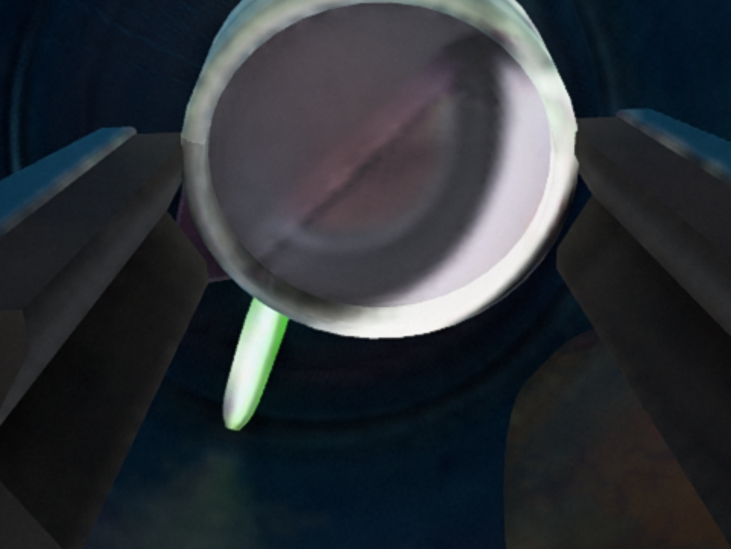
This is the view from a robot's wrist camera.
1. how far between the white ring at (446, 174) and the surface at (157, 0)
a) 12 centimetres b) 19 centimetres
b)
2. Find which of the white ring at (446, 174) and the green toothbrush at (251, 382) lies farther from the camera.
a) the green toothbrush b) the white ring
a)
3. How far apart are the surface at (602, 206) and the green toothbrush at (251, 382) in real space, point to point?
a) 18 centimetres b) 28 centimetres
a)
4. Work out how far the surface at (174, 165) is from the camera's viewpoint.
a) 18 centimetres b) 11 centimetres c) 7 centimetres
b)
